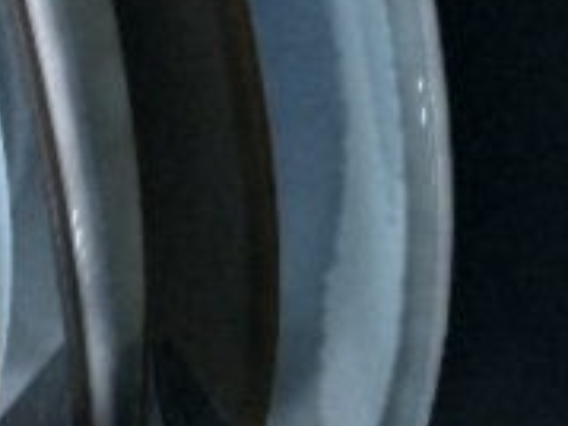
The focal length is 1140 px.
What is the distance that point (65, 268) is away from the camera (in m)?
0.101

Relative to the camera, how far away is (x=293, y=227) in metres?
0.197

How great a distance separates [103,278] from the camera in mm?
103

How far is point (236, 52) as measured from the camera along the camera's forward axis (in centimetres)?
13.0

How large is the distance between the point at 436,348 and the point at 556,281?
0.028 meters

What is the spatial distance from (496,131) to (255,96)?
0.147 ft

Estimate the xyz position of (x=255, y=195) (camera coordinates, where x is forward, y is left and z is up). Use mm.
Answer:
(136, 4, 2)

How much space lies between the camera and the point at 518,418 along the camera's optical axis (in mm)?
178

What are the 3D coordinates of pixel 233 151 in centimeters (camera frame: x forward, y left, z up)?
(14.0, 0.6, 0.8)

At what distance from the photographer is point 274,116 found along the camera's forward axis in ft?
0.633

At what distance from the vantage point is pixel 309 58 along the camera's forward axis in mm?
178

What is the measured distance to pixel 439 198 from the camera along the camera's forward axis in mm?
133

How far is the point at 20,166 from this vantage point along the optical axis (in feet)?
0.597

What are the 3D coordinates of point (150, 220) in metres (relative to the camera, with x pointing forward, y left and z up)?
(0.185, 0.022, -0.001)

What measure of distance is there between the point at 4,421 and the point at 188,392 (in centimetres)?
2.1
